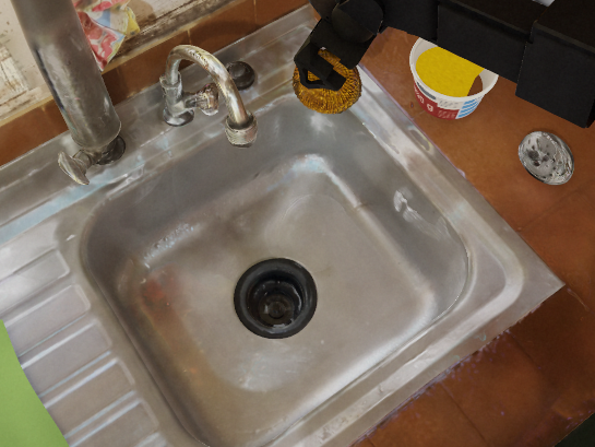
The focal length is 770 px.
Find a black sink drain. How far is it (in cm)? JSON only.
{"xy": [277, 301], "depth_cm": 111.0}
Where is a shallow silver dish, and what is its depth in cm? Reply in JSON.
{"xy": [545, 154], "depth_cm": 98.3}
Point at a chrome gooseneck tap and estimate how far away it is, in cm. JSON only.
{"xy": [238, 116], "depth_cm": 79.0}
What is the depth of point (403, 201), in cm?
103.4
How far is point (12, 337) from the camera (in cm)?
87.6
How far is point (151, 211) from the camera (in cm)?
104.9
